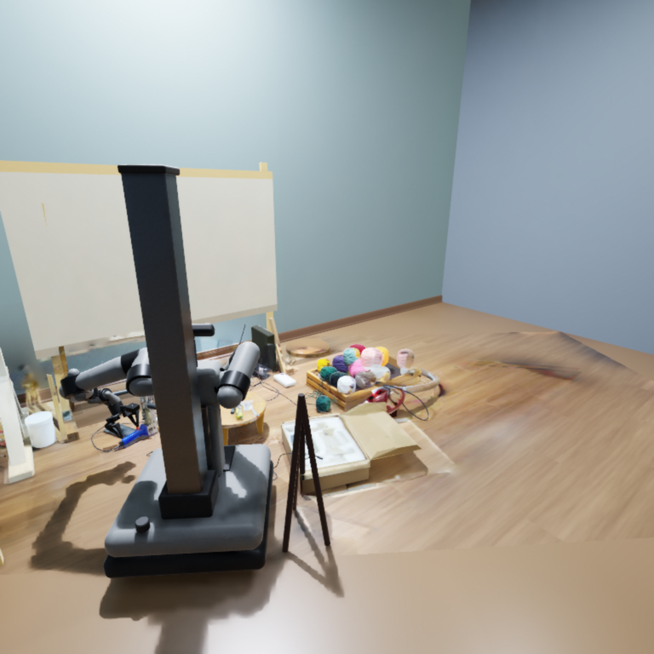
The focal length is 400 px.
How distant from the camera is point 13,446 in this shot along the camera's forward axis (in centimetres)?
179.4

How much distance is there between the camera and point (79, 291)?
6.550ft

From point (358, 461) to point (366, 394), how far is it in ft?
2.226

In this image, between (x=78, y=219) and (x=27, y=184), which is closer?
(x=27, y=184)

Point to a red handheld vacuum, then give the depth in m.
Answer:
(393, 399), 2.131 m

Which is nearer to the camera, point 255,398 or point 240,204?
point 255,398

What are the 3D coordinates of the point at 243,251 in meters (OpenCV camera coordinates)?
(-0.525, -0.471, 2.508)

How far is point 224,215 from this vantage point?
2.371m

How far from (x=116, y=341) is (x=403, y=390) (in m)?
1.578

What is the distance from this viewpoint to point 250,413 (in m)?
1.964

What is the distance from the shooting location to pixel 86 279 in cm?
200.2

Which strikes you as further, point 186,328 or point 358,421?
point 358,421

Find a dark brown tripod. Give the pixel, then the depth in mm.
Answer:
(299, 456), 1371 mm

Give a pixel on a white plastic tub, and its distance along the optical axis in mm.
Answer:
(48, 437), 1941 mm

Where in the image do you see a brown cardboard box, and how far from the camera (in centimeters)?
[380,426], 195.5 centimeters

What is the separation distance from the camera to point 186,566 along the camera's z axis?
1219mm

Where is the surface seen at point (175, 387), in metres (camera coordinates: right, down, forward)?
(-0.424, 0.171, 1.125)

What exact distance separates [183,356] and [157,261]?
10.29 inches

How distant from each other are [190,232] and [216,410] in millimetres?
1310

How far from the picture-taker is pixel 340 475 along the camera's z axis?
167.8cm

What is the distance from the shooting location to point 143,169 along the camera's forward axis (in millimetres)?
937

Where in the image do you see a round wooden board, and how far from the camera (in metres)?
(301, 350), 3.058 metres
